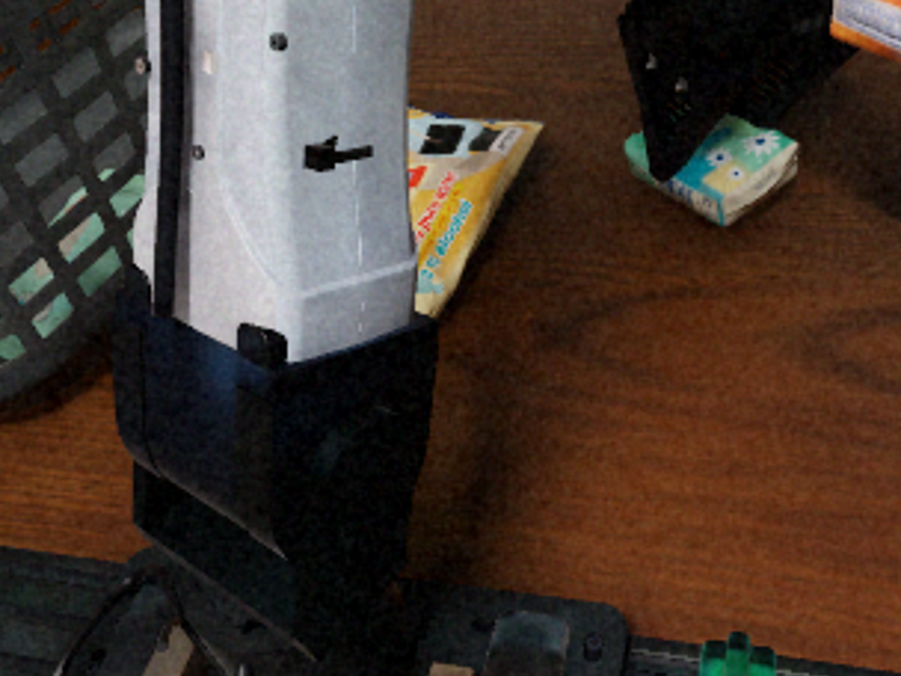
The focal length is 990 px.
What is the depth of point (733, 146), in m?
0.491
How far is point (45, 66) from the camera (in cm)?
43.5
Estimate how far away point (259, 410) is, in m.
0.234
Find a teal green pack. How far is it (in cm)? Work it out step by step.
Pixel: (757, 161)
Edges: (683, 203), (735, 115)
Size in the image = sqrt((735 - 683)^2 + (203 - 115)^2) = 102 px
True size: about 5.4 cm
Distance from the camera = focal length * true size / size in the image = 990 * 5.4 / 102 = 52.4 cm
